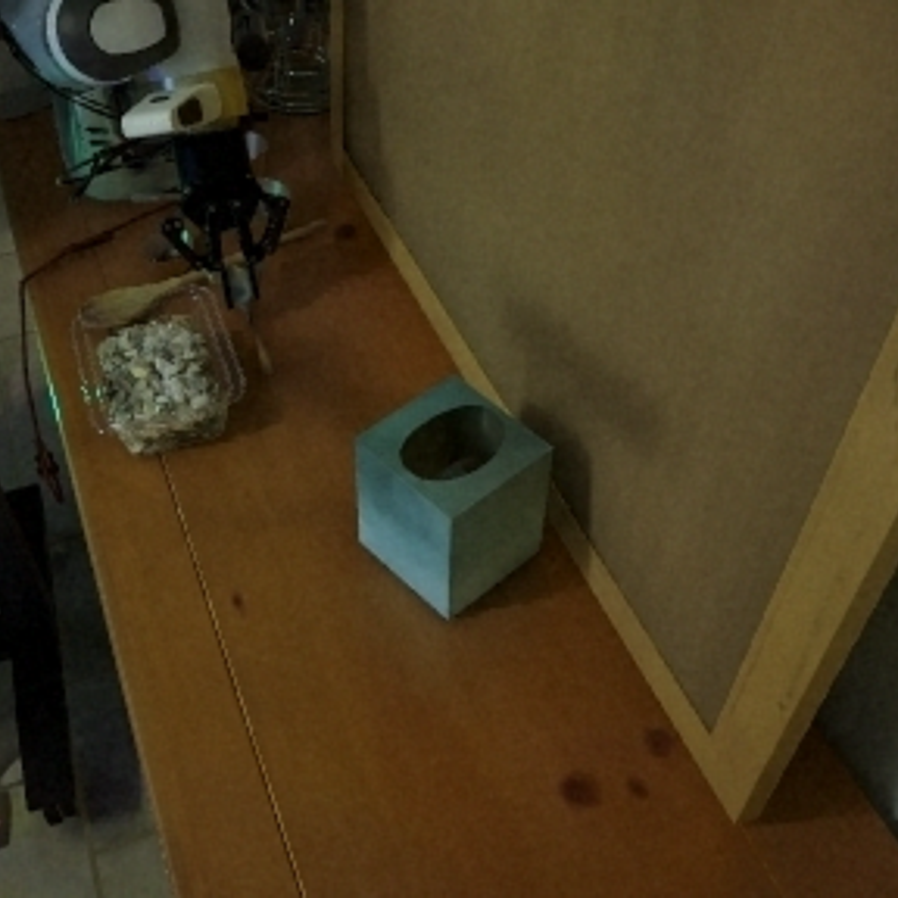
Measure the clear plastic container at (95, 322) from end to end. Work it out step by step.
True size ≈ 14.3 cm
Endpoints: (84, 390), (233, 353)
Apparent size = √((233 − 84)² + (390 − 353)²) = 154 px
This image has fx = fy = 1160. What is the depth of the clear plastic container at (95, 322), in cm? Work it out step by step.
Depth = focal length × true size / apparent size = 1160 × 14.3 / 154 = 107.7 cm
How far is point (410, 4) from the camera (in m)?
1.062
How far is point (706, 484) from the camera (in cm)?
75.2
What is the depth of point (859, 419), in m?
0.588
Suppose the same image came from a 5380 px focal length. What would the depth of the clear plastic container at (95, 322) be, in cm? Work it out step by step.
Depth = focal length × true size / apparent size = 5380 × 14.3 / 154 = 499.6 cm
